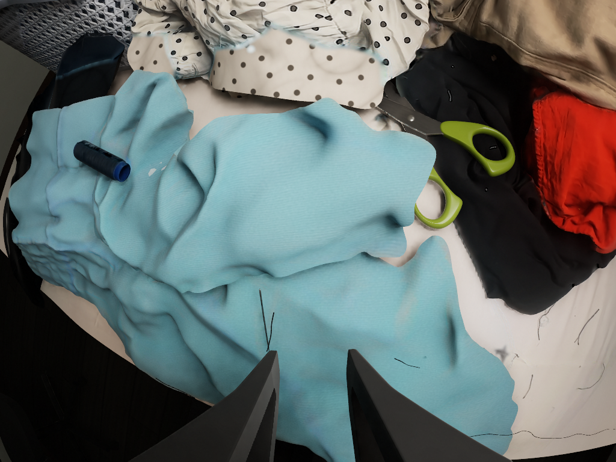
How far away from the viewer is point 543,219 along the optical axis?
168mm

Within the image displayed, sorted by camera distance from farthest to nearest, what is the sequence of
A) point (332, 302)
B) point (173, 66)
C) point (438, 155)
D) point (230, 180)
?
point (173, 66) → point (438, 155) → point (332, 302) → point (230, 180)

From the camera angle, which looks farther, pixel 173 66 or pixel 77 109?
pixel 173 66

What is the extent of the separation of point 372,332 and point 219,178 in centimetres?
13.0

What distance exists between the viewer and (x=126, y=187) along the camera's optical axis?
7.71 inches

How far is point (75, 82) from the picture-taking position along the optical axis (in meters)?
0.207

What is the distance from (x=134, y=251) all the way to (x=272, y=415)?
6.46 inches

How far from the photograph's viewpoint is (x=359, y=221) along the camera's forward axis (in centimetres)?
15.8

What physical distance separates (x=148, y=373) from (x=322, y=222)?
0.687ft

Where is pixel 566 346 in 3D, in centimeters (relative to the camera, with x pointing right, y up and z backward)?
(24.2, -10.8, -17.1)

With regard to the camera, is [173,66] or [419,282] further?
[173,66]

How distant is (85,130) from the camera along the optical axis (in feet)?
0.626

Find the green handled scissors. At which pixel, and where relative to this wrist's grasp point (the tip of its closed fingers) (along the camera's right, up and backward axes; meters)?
(423,124), offset (0.093, 0.138, -0.106)

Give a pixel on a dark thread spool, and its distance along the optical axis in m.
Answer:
(111, 171), 0.173 m

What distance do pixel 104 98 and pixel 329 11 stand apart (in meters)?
0.204

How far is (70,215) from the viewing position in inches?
7.58

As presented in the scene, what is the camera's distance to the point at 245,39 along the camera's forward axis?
0.177m

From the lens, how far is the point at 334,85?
0.649 ft

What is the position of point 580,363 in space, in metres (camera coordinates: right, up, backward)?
(0.268, -0.130, -0.164)
